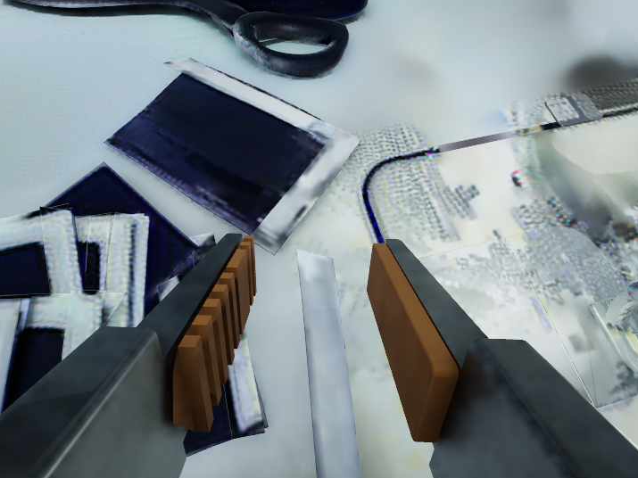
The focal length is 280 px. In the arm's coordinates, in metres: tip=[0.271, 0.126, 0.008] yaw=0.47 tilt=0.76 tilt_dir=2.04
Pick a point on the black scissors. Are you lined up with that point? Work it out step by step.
Black scissors: pixel (305, 9)
Spot straight below the gripper: (310, 295)
Gap right in the image ≈ -0.009 m
Gap up in the image ≈ 0.166 m
Image right, in the arm's axes = (cos(yaw), sin(yaw)) = (cos(0.47), sin(0.47)) = (0.892, 0.453)
Image up, in the arm's axes = (-sin(yaw), cos(yaw)) = (-0.453, 0.892)
Move = gap right × image right + gap up × image up = -0.009 × (0.892, 0.453) + 0.166 × (-0.453, 0.892) = (-0.083, 0.144) m
Target = tip + move = (0.271, 0.126) + (-0.083, 0.144) = (0.188, 0.270) m
Length of the move = √((-0.083)² + 0.144²) = 0.166 m
Lined up (within 0.02 m)? 0.166 ≥ 0.02, so no
